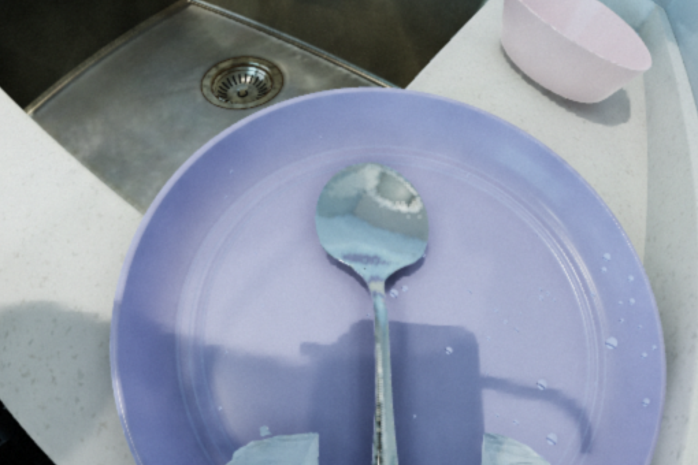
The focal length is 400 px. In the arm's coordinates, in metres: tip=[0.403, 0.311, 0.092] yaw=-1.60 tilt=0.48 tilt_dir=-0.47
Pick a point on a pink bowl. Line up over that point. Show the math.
Pink bowl: pixel (601, 49)
Where the gripper would land: (387, 463)
Offset right in the picture ≈ 0.179 m
Offset up in the picture ≈ 0.268 m
Picture right, in the arm's axes = (cos(yaw), sin(yaw)) = (cos(-1.60), sin(-1.60)) = (-0.029, -1.000)
Picture up, in the arm's axes = (-sin(yaw), cos(yaw)) = (1.000, -0.029)
Move = offset right * picture right + offset up * picture up = 0.179 * (-0.029, -1.000) + 0.268 * (1.000, -0.029) = (0.263, -0.187) m
Goal = tip + move = (0.403, 0.311) + (0.263, -0.187) = (0.666, 0.124) m
Length of the move = sqrt(0.263^2 + (-0.187)^2) = 0.323 m
Already lined up (within 0.02 m)? 0.323 >= 0.02, so no
